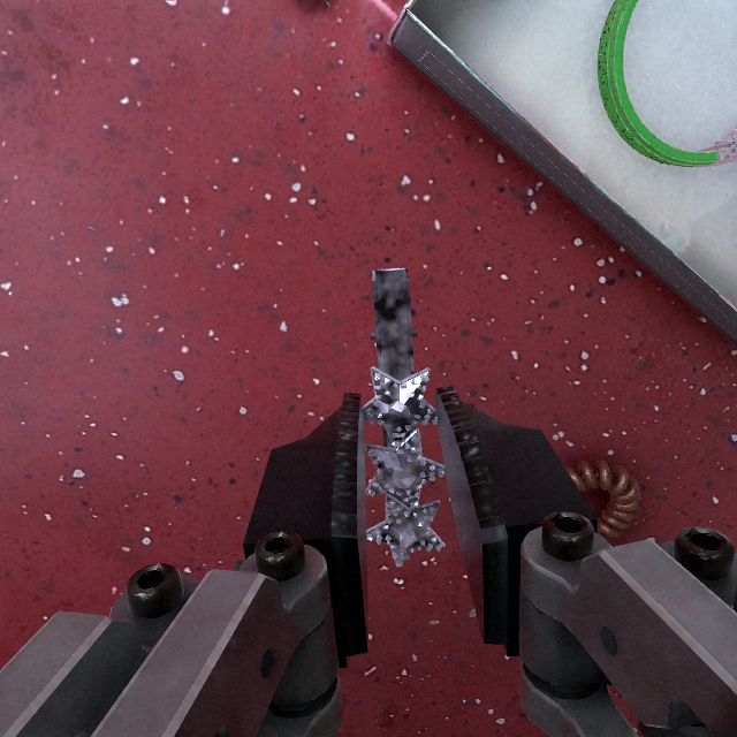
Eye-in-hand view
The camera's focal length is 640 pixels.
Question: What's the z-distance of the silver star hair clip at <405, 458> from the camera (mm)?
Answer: About 133 mm

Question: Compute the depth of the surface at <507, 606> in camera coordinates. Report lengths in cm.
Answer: About 8.1 cm

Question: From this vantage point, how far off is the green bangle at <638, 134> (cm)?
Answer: About 22.6 cm

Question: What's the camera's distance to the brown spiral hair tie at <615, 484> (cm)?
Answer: About 26.4 cm

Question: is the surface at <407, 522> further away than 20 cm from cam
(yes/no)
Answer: No

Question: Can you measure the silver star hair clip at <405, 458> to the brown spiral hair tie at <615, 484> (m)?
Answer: About 0.164 m

